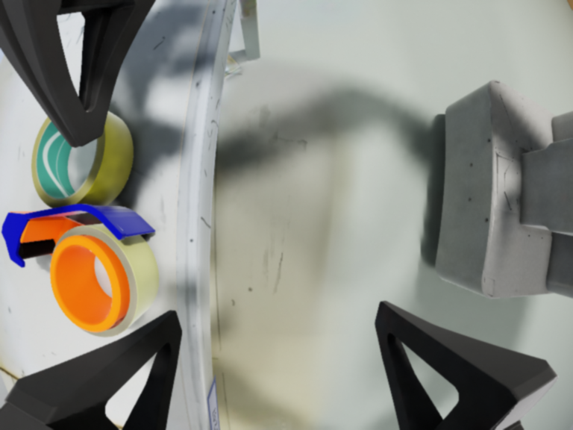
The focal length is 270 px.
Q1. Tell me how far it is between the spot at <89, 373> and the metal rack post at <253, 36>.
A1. 69.6 cm

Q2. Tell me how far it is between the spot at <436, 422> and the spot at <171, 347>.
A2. 10.9 cm

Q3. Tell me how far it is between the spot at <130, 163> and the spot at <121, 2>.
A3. 15.8 cm

